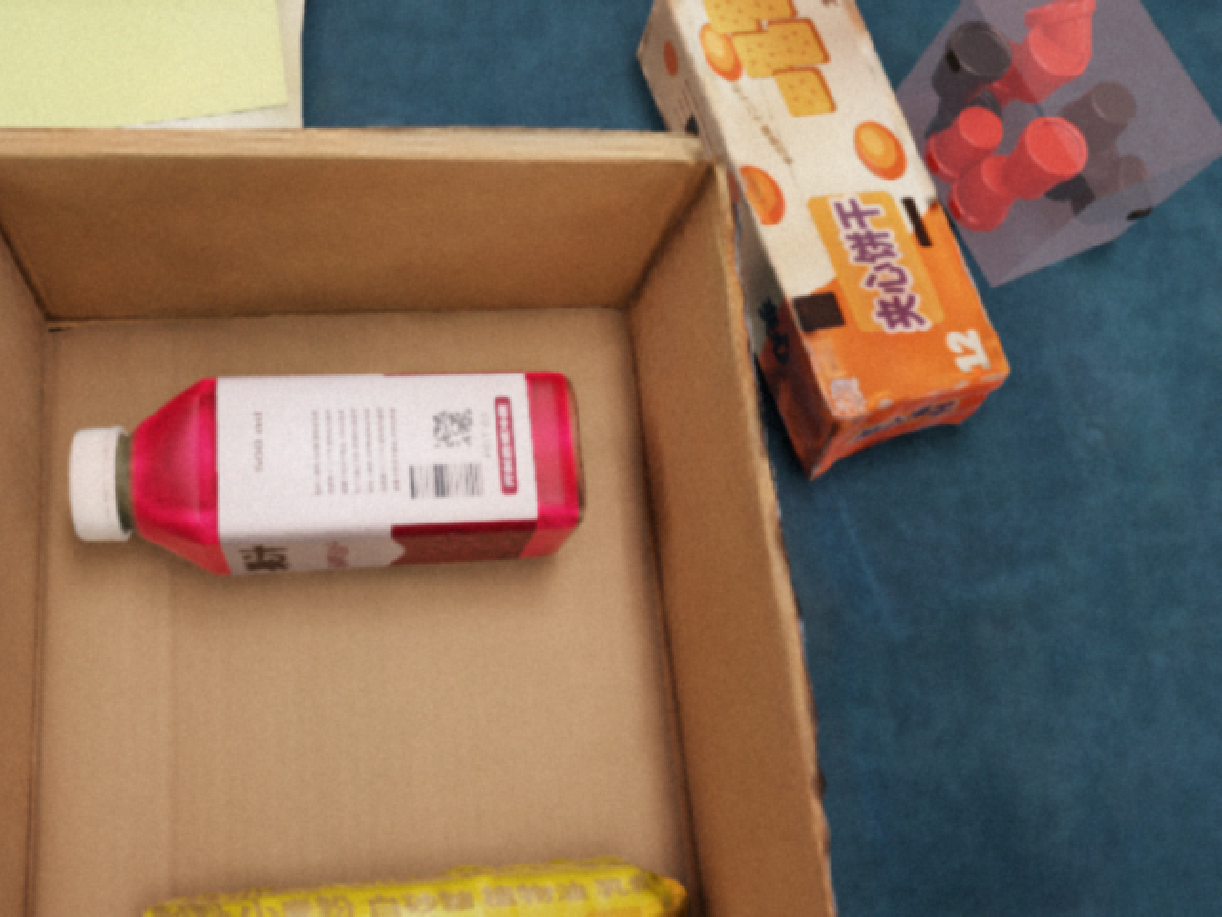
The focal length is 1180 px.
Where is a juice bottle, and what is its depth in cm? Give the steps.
Position in the image: (329, 453)
Endpoints: (116, 482), (581, 457)
Apparent span = √((581 - 116)² + (482 - 457)²) = 466 px
Real span ≈ 16.6 cm
Depth = focal length × real span / apparent span = 1180 × 16.6 / 466 = 42.0 cm
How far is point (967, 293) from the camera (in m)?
0.50
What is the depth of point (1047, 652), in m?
0.52
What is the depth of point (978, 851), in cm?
48.2
